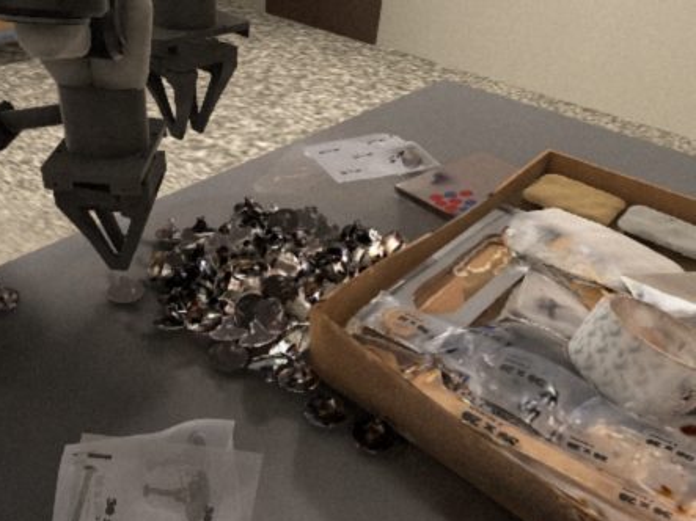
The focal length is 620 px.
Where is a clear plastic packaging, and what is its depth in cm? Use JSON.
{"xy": [541, 364], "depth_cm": 39.9}
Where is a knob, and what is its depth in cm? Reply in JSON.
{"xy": [121, 286], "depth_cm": 51.5}
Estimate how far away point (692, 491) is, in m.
0.350
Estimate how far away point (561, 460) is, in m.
0.364
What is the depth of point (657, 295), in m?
0.491
